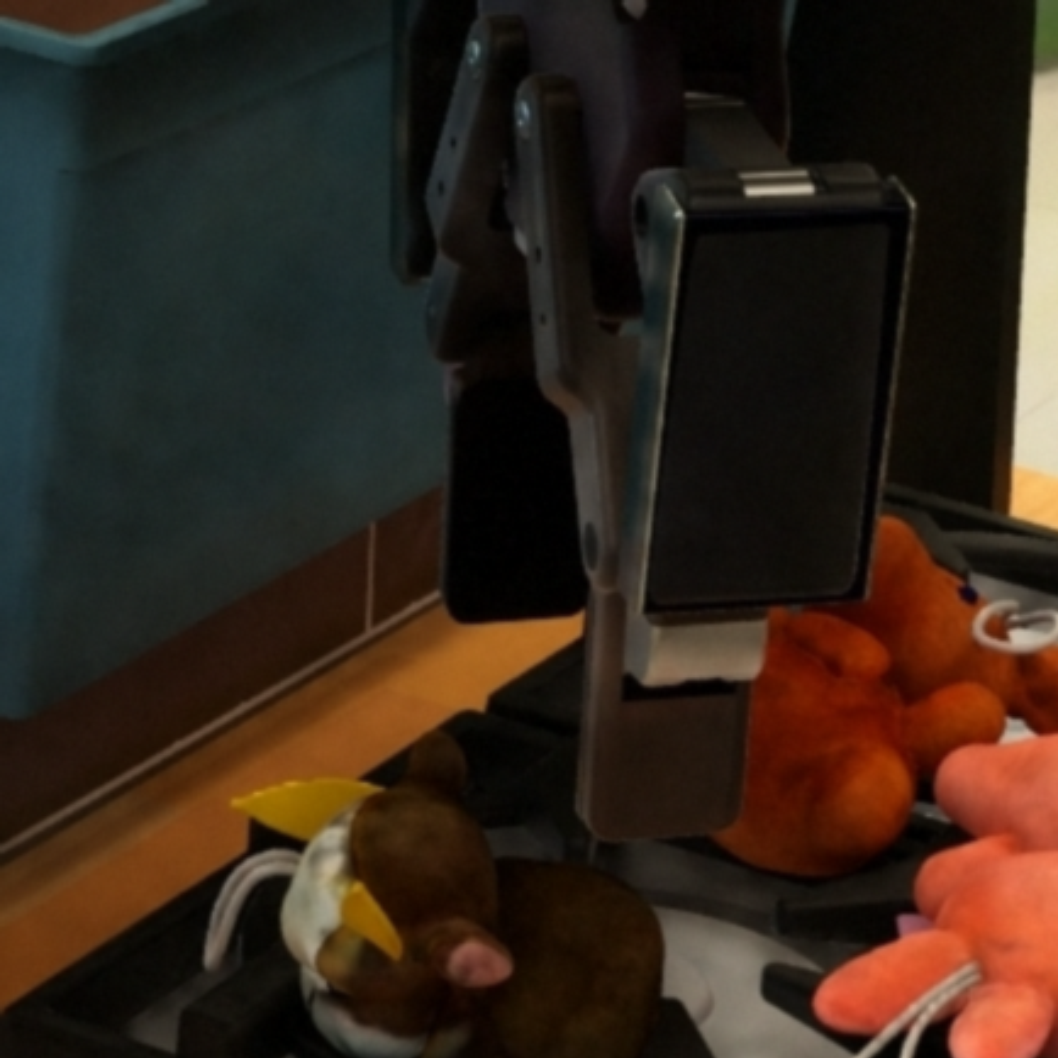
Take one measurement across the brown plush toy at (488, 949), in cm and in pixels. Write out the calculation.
True span ≈ 7.0 cm
Edge pixels: (238, 799), (648, 1045)
Span in pixels = sqrt((648 - 238)^2 + (1045 - 799)^2) = 478 px
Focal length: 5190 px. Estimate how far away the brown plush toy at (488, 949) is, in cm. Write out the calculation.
Distance = focal length * true span / span in pixels = 5190 * 7.0 / 478 = 76.0 cm
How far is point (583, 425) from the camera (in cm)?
68.1
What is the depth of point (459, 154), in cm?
71.7
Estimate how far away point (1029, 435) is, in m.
2.694
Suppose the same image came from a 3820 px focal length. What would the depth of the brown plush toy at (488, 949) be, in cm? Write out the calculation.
Distance = focal length * true span / span in pixels = 3820 * 7.0 / 478 = 55.9 cm
